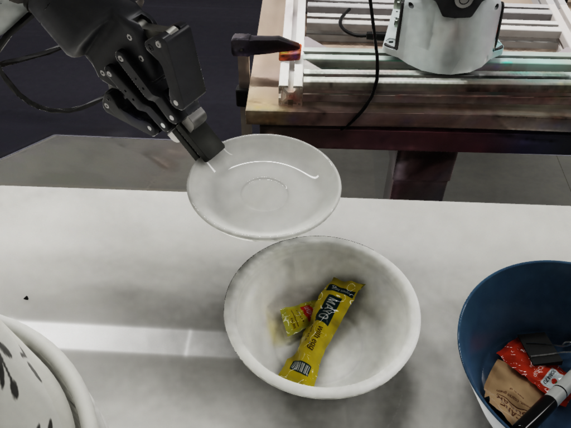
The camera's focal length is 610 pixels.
* **the point at (556, 9) minus the condiment sachet at (298, 317) depth:** 0.583 m
* **viewer distance to the small white dish at (241, 186):** 0.491 m
* **the binder clip at (538, 349) camera range:** 0.500 m
* **camera range to the yellow sachet at (306, 373):** 0.482 m
